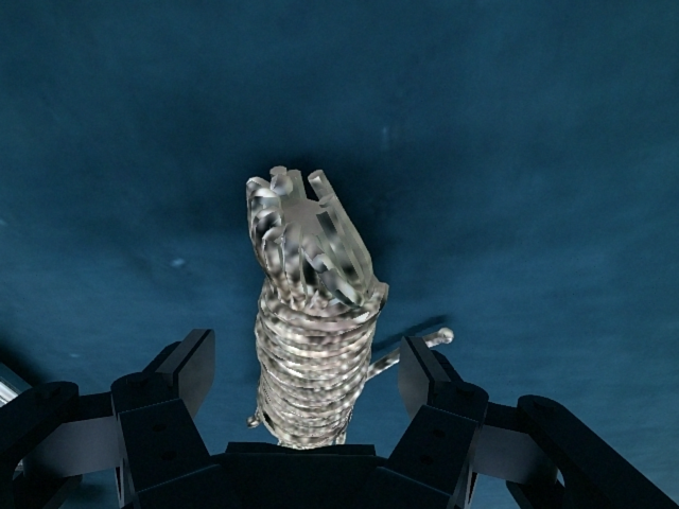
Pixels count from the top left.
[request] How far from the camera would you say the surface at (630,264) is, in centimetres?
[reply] 16 centimetres
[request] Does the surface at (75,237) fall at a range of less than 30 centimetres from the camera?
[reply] yes
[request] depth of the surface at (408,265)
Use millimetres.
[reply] 158 millimetres
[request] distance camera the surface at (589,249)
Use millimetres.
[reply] 153 millimetres
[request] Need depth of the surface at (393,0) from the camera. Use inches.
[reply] 4 inches
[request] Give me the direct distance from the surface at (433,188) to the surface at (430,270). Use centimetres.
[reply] 4 centimetres
